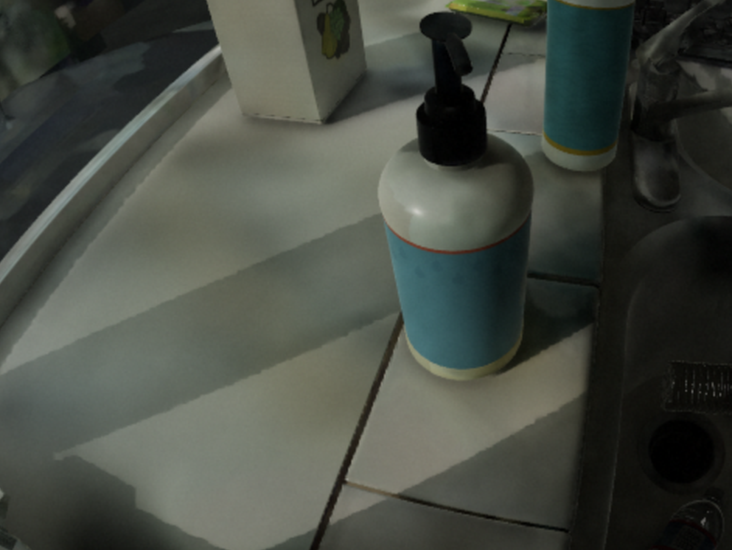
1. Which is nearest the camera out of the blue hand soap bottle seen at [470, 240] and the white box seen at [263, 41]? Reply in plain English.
The blue hand soap bottle is in front.
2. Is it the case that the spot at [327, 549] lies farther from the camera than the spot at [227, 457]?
no
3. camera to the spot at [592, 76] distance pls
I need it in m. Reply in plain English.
About 0.308 meters from the camera.
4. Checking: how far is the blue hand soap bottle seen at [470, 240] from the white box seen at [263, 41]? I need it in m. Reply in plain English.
I'd say 0.313 meters.
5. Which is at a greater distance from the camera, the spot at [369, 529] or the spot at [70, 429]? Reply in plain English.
The more distant is the spot at [70, 429].
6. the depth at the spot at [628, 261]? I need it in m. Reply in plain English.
Roughly 0.419 meters.
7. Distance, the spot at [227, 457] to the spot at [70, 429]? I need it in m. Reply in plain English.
Approximately 0.115 meters.
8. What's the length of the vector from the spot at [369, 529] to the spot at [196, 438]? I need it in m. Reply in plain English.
Looks like 0.109 meters.
